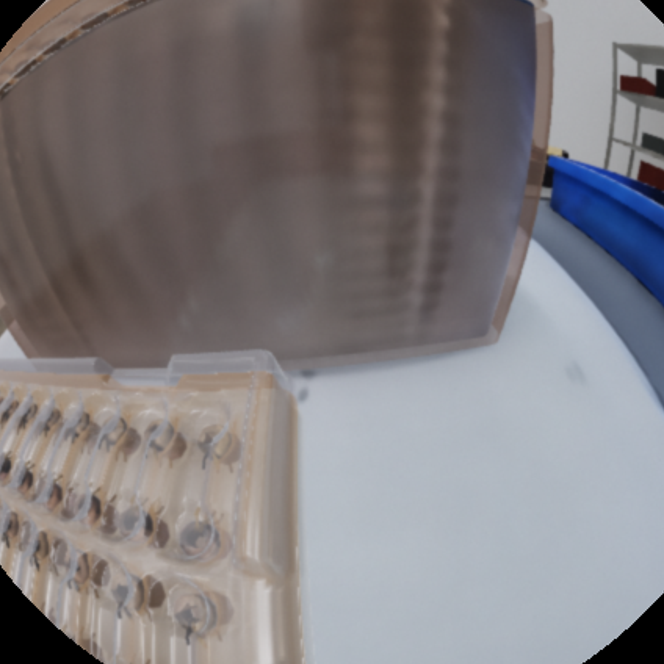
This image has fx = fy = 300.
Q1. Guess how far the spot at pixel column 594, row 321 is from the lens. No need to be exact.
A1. Around 10 cm.

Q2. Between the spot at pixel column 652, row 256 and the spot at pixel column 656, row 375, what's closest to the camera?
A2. The spot at pixel column 656, row 375.

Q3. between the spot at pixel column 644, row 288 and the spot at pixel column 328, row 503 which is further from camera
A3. The spot at pixel column 644, row 288.

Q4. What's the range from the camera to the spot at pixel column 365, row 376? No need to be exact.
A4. Around 10 cm.

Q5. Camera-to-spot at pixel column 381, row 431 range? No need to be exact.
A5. Around 8 cm.

